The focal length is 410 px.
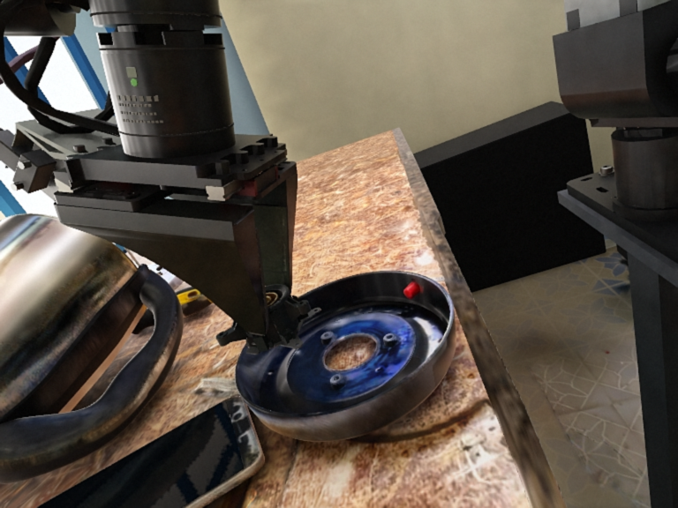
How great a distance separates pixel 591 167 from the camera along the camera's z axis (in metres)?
1.774

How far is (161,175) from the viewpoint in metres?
0.191

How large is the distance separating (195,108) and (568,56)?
0.246 m

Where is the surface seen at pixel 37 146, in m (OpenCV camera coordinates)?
(-0.172, -0.061, 0.235)

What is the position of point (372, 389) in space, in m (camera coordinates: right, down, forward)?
(0.020, 0.081, 0.245)

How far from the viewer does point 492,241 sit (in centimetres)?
195.0

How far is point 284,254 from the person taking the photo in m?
0.260

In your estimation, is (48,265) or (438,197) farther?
(438,197)

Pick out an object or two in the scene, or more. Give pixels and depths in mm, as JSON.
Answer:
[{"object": "kettle bottom cover", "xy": [415, 310], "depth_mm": 315}, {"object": "black kettle base connector", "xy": [292, 318], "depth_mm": 252}]

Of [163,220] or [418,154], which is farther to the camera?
[418,154]

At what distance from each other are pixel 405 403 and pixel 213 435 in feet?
0.407

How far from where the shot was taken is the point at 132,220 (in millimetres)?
197

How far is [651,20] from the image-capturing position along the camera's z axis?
22.6cm

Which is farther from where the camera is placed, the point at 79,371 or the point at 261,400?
the point at 79,371

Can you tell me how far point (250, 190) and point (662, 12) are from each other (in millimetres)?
245

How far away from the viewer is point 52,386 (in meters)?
0.298

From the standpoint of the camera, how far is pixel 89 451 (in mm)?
280

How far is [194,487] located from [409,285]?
0.621 feet
